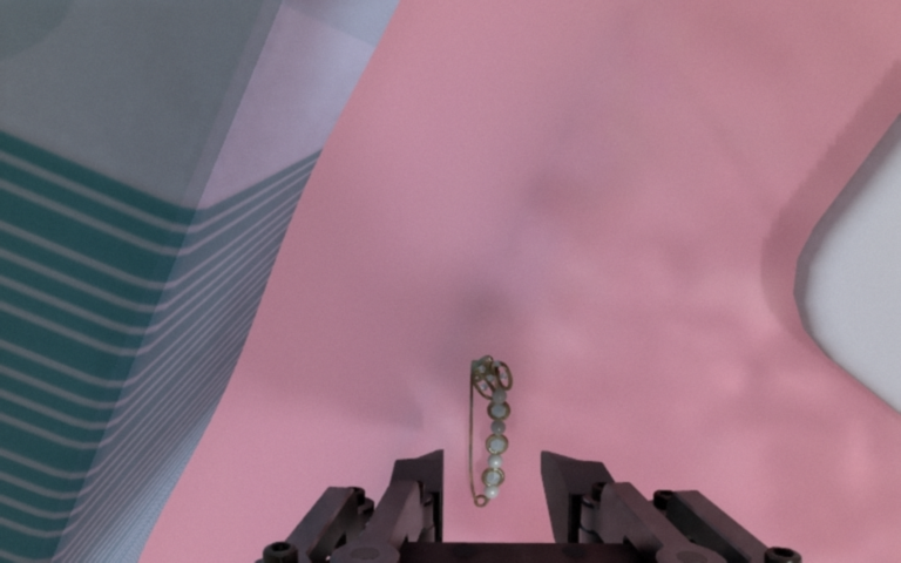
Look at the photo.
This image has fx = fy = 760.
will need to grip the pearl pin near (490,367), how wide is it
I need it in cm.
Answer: Approximately 1.2 centimetres
